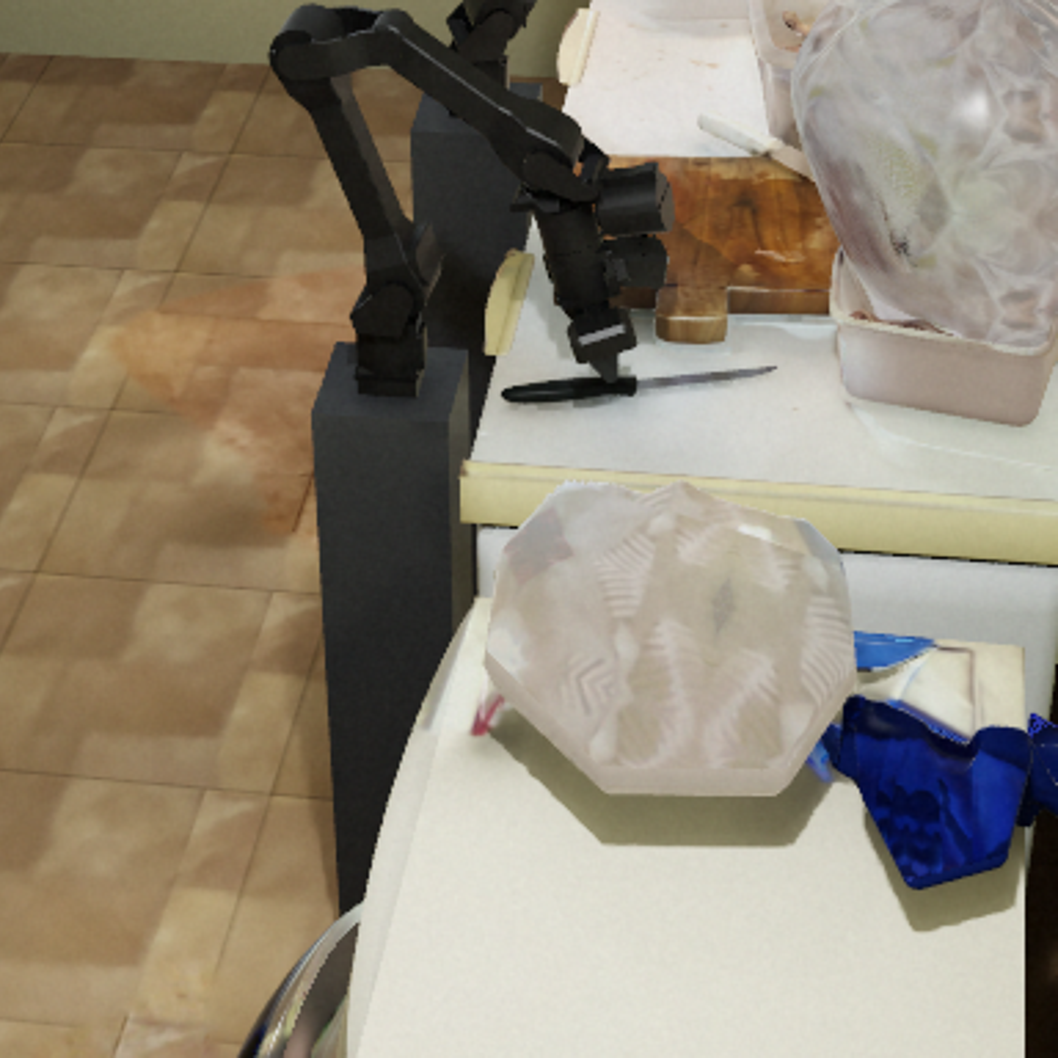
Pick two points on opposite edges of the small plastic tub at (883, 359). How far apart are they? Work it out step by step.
Real size: about 21.8 cm
Opposite edges: (832, 318), (1049, 382)
Size in the image = sqrt((1049 - 832)^2 + (382 - 318)^2) = 226 px
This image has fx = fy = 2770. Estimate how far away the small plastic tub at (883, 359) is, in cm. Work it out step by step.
Depth = focal length * real size / size in the image = 2770 * 21.8 / 226 = 267.2 cm
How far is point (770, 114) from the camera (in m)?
3.201
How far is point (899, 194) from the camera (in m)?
2.677
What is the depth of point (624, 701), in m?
2.188
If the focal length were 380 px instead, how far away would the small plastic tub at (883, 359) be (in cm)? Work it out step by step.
Depth = focal length * real size / size in the image = 380 * 21.8 / 226 = 36.7 cm
